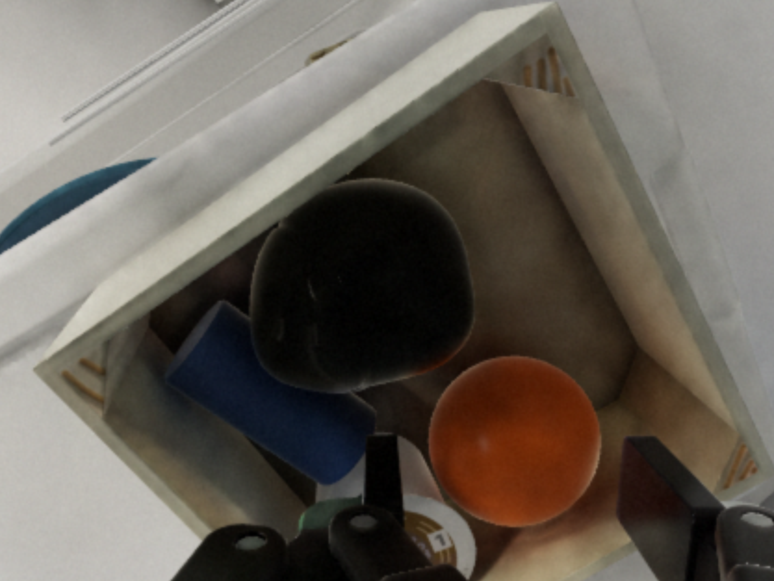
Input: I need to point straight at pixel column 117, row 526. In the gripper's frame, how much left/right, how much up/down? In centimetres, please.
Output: left by 11.8 centimeters and down by 4.9 centimeters
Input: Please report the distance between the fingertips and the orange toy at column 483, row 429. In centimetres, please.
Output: approx 2.2 centimeters
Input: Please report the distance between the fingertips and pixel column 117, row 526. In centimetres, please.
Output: approx 14.1 centimeters
